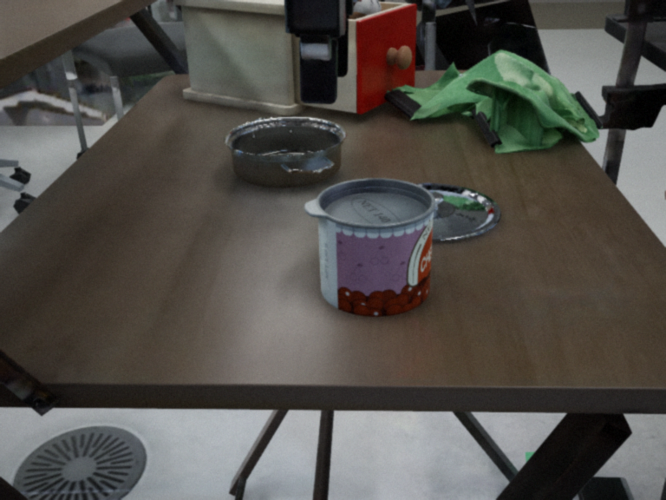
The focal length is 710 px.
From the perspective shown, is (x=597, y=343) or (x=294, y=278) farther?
(x=294, y=278)

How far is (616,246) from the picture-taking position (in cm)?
45.8

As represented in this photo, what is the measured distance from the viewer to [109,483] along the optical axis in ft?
4.067

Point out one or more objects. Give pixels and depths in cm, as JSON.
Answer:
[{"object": "green towel", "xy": [541, 104], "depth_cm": 60.9}, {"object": "metal pot", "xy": [269, 148], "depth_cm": 62.6}]

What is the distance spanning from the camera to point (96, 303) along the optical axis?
41.1 centimetres

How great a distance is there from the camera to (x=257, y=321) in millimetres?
390

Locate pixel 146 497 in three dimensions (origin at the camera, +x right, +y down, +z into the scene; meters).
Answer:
(-0.317, 0.421, 1.211)

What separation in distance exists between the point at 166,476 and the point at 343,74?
0.975 meters

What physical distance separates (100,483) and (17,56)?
39.04 inches

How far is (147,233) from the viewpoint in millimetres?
493

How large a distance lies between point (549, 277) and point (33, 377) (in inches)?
11.35

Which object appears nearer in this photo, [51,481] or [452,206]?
[452,206]

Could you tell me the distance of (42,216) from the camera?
0.523 meters

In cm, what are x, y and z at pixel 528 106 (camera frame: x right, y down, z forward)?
(17.0, -12.4, 61.8)

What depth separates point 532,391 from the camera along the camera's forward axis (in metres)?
0.335

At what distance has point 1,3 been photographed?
0.618m

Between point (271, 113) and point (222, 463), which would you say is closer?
point (271, 113)

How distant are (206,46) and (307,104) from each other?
0.130 m
